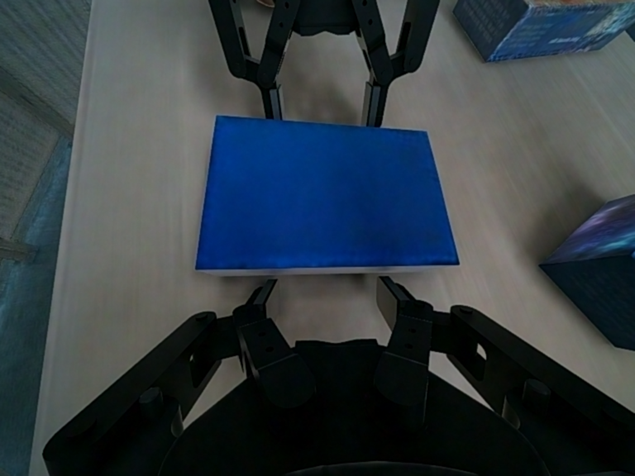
Prompt: How far off is the spot at pixel (132, 162) from the blue box at (277, 193)? Measure in millimetres.
Response: Measured point to point, the blue box at (277, 193) and the spot at pixel (132, 162) are 134 mm apart.

Prompt: Between the spot at pixel (259, 69) and the spot at pixel (455, 134), what's the distance? Measure in millimetres.
Response: Measured point to point, the spot at pixel (259, 69) and the spot at pixel (455, 134) are 198 mm apart.

Prompt: Is it the blue box at (277, 193) or the spot at pixel (132, 162) that's closer to the camera?
Response: For the blue box at (277, 193) versus the spot at pixel (132, 162), closer to the camera is the blue box at (277, 193).

Prompt: what's the gap in depth from the spot at pixel (259, 69) to the spot at pixel (483, 122)
Measure in millimetres.
Response: Seen from the camera, the spot at pixel (483, 122) lies further off than the spot at pixel (259, 69) by about 87 mm.

Prompt: Next, the distance between the spot at pixel (483, 122) and the spot at pixel (508, 371). Measure in millimetres.
Response: In the real scene, the spot at pixel (483, 122) and the spot at pixel (508, 371) are separated by 262 mm, point to point.

Prompt: What depth would a depth sensor at the camera report for the spot at pixel (532, 335)? Measure in millimetres.
Response: The spot at pixel (532, 335) has a depth from the camera of 170 mm.

Prompt: Give the 3D distance separating the spot at pixel (241, 142) and the spot at pixel (532, 335). Measure in millimetres.
Response: The real-world distance between the spot at pixel (241, 142) and the spot at pixel (532, 335) is approximately 262 mm.

Prompt: How much more distant than the spot at pixel (508, 371) is the spot at pixel (455, 134)? Measure in millimetres.
Response: The spot at pixel (455, 134) sits deeper in the scene than the spot at pixel (508, 371), by 154 mm.

